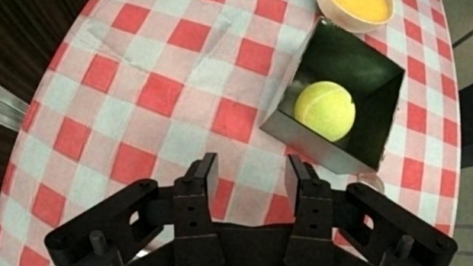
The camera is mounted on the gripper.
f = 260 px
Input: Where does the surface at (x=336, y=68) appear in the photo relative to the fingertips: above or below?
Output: Above.
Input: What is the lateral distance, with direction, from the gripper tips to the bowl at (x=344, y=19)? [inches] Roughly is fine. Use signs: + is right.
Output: 4
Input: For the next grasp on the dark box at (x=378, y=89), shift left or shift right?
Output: right
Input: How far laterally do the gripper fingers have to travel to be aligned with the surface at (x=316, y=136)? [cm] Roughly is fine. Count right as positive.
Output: 5
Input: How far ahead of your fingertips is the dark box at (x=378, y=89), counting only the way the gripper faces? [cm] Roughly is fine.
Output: 13
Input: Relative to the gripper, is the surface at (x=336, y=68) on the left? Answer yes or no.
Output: No.
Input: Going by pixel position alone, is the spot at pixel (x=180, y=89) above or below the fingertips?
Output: Above.
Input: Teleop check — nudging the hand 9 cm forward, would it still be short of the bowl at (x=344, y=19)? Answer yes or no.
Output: Yes.
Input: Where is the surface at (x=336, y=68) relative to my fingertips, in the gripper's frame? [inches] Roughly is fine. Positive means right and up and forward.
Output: 4, 2, 6
